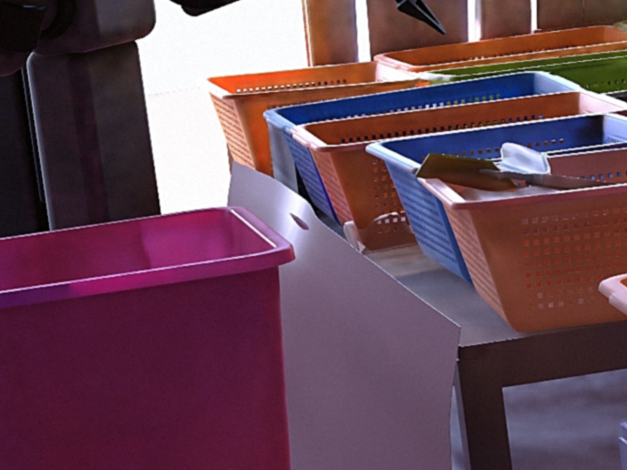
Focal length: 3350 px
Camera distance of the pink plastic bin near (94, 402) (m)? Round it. Around 3.8 m.
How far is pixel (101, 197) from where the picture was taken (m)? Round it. Around 4.5 m.
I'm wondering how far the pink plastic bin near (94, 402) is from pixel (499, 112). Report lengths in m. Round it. Around 0.6 m.
